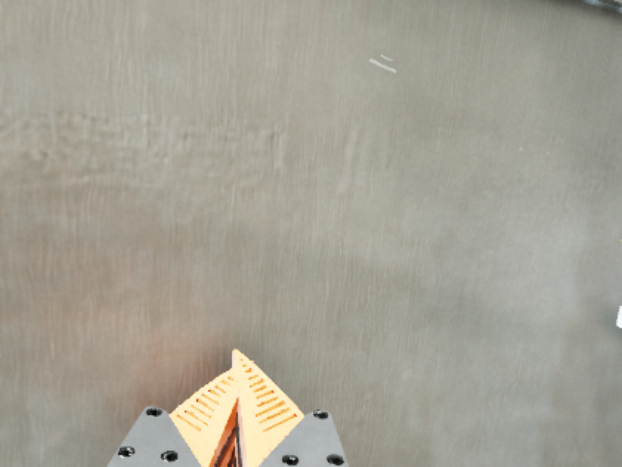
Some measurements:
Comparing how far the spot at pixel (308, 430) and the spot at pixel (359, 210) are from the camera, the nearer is the spot at pixel (308, 430).
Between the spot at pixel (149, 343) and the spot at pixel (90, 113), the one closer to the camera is the spot at pixel (90, 113).
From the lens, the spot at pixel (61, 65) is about 14.7 cm away.
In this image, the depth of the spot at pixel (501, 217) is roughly 28.6 cm.
